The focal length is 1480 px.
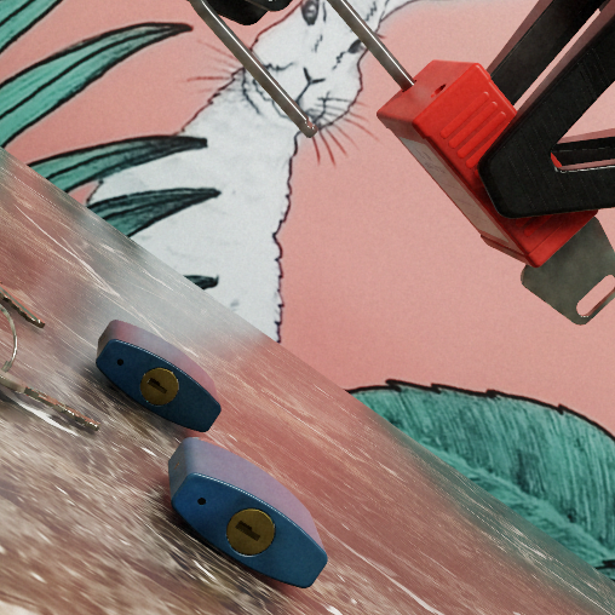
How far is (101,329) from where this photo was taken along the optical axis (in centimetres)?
49.0

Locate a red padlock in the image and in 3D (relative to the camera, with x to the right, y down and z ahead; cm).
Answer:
(455, 111), at (3.2, -4.3, 32.4)

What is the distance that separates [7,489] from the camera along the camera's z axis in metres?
0.275

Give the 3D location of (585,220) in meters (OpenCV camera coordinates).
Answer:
(0.063, -0.020, 0.334)

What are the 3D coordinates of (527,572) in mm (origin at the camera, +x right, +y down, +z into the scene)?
(91, 110, 610)

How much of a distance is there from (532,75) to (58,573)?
18.2 centimetres

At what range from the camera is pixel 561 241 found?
1.096 ft

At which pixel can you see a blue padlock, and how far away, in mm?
(224, 509), 325 mm

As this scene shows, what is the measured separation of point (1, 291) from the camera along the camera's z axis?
0.431 meters

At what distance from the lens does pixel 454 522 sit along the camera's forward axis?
0.607m

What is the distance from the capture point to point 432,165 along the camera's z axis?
1.133ft

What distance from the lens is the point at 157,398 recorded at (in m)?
0.416

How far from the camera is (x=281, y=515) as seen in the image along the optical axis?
32.7 centimetres
